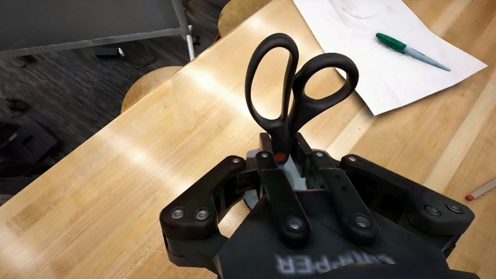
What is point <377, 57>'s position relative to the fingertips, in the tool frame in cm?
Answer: Right 20.5 centimeters, up 5.6 centimeters, forward 21.1 centimeters
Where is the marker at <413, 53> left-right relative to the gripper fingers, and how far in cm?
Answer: Right 26.2 centimeters
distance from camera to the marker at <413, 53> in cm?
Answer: 33.7 centimeters
